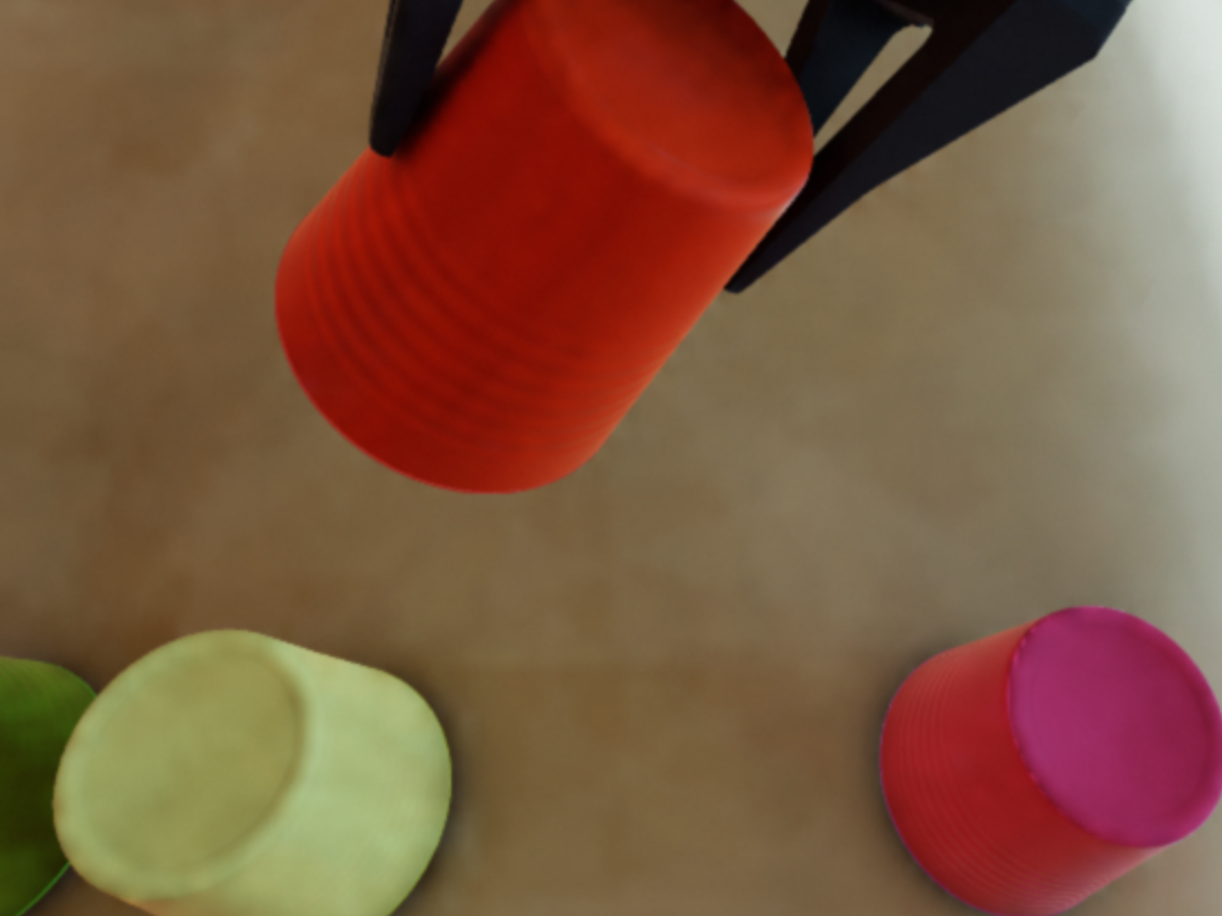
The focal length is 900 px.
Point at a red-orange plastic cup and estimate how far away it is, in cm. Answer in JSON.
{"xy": [573, 199], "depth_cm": 12.4}
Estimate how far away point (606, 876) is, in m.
0.255
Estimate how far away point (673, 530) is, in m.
0.312
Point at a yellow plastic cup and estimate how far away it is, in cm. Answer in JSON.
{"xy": [233, 843], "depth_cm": 18.1}
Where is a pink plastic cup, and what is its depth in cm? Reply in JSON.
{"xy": [1046, 756], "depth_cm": 20.2}
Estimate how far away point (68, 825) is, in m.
0.180
